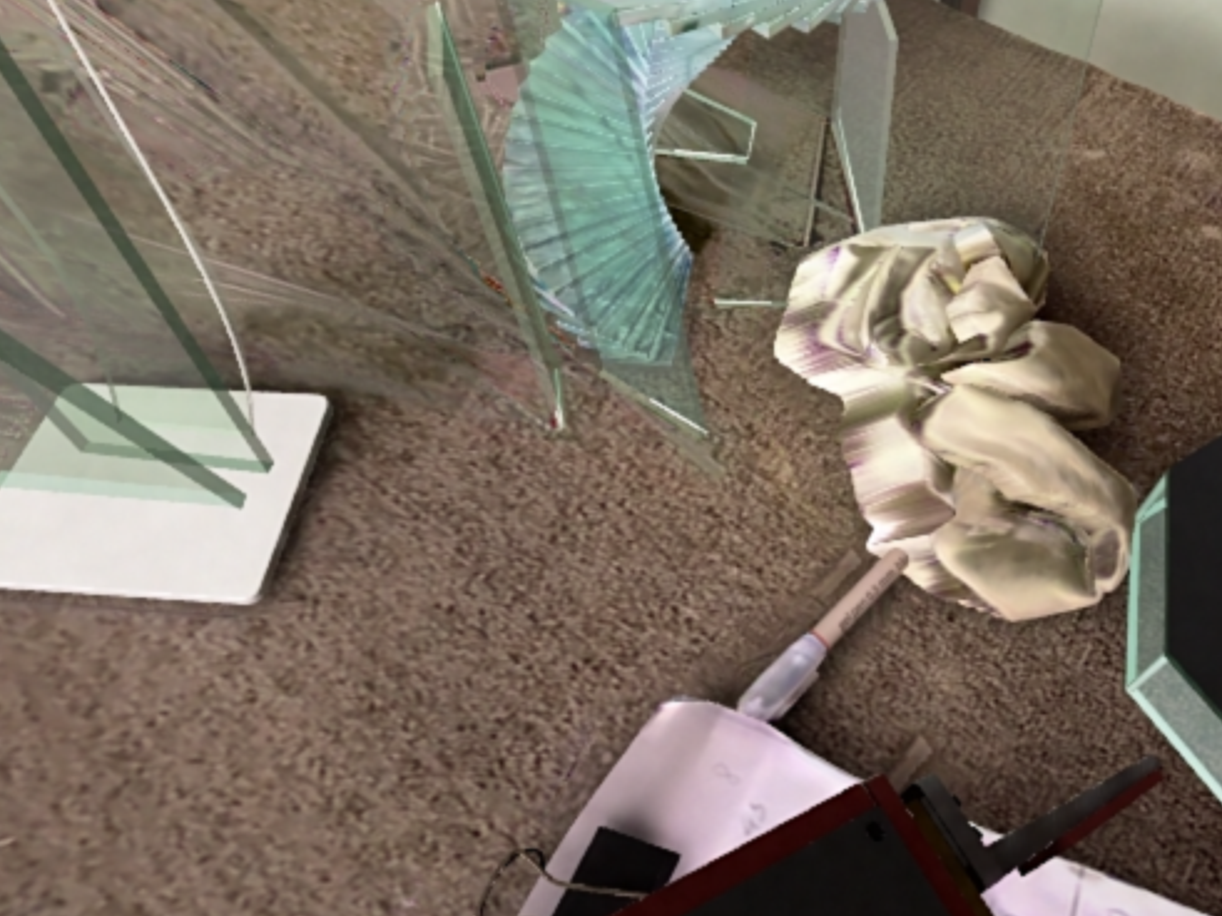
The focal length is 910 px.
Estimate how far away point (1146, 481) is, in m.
0.371
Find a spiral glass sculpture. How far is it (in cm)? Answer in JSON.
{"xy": [902, 75], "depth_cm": 31.7}
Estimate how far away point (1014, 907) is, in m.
0.281
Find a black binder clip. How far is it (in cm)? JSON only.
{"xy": [603, 894], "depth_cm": 28.3}
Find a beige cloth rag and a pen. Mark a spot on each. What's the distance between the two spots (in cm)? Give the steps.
Beige cloth rag: at (981, 372), depth ≈ 31.5 cm
Pen: at (882, 573), depth ≈ 34.2 cm
Offset across the image ≈ 7.9 cm
Depth offset = 34.2 - 31.5 = 2.7 cm
Distance = √(offset across the image² + depth offset²) = √(7.9² + 2.7²) = 8.3 cm
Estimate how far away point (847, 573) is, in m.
0.354
